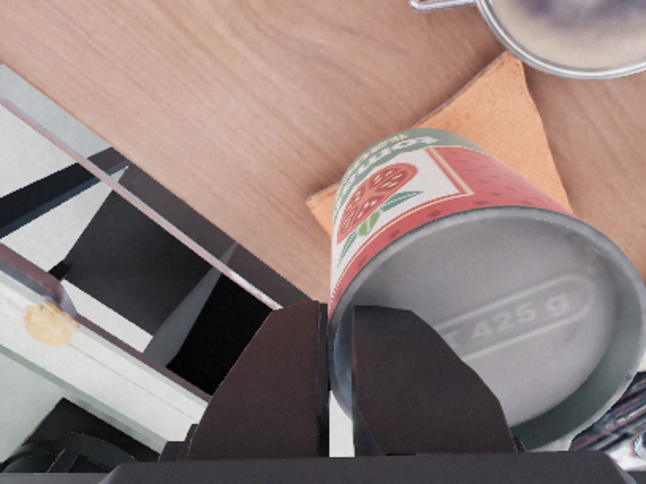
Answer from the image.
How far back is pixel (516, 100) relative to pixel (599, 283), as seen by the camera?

8.5 cm

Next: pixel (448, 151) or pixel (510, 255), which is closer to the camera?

Pixel (510, 255)

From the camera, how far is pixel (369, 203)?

10.5 cm

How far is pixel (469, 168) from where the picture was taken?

9.9 cm

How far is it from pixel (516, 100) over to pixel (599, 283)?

10.9 cm

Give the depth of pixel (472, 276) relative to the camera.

8.8 cm

